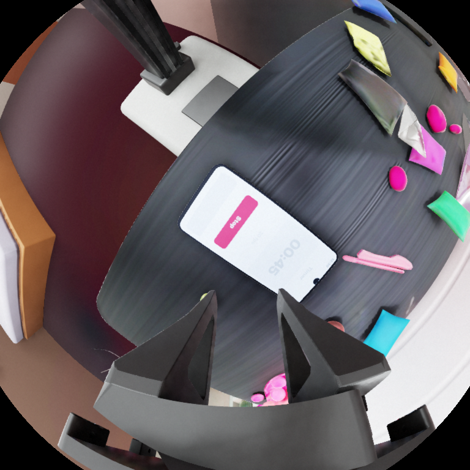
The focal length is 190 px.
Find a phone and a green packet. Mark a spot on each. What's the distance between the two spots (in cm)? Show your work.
Phone: pixel (232, 212), depth ≈ 16.1 cm
Green packet: pixel (448, 208), depth ≈ 12.2 cm
Gap in the image plane ≈ 25.2 cm
Depth gap = 16.1 - 12.2 = 3.9 cm
Total distance = √(gap in the image plane² + depth gap²) = √(25.2² + 3.9²) = 25.5 cm
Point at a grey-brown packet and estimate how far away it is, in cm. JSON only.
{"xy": [387, 105], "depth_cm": 11.6}
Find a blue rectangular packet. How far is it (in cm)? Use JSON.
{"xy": [376, 339], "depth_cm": 17.3}
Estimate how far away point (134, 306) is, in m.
0.20
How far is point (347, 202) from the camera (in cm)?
16.3
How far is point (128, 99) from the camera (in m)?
0.56
